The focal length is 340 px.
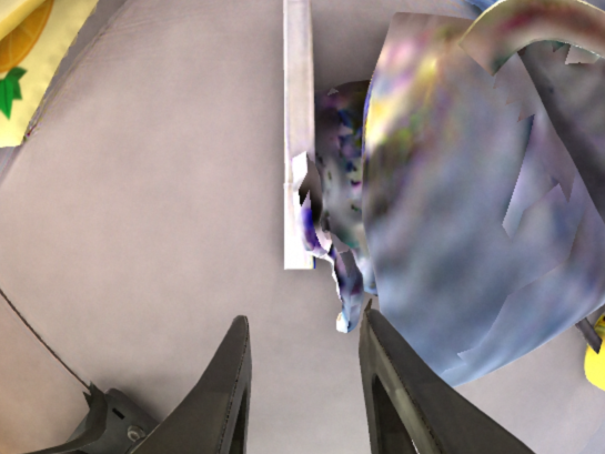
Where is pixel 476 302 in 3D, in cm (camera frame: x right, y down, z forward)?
(6.2, 2.7, 10.6)

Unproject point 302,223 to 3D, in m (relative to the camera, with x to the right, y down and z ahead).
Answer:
(0.000, -0.002, 0.163)

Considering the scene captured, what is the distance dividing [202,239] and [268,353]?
82 mm

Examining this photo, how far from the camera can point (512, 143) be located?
0.362 ft

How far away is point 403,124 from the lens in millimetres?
134

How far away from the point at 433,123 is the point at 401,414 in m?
0.107

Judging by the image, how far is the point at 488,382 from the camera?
0.208 metres

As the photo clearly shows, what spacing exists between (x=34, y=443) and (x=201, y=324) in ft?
0.741

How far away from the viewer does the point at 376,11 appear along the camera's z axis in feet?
0.663

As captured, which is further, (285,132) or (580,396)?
(580,396)

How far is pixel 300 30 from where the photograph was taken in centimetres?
16.7

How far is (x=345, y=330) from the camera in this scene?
175mm

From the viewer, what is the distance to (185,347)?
7.75 inches

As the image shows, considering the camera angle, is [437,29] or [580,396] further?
[580,396]

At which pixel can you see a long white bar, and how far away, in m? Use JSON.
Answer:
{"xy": [301, 94], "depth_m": 0.172}

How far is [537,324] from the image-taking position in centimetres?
10.8

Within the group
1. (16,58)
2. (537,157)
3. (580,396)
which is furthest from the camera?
(580,396)
